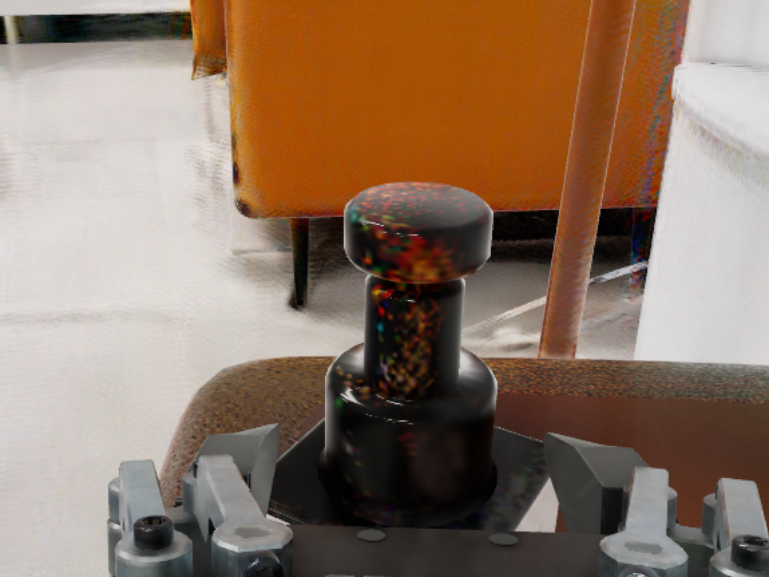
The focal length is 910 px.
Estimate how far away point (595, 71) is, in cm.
68.0
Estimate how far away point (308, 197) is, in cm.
132.2
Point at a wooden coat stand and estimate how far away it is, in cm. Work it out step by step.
Location: (614, 35)
Opposite edges: (565, 175), (605, 181)
Size in pixels = √((605 - 565)² + (181 - 175)²) = 40 px
True size ≈ 3.1 cm
Depth = focal length × true size / size in pixels = 910 × 3.1 / 40 = 70.5 cm
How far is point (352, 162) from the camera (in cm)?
130.5
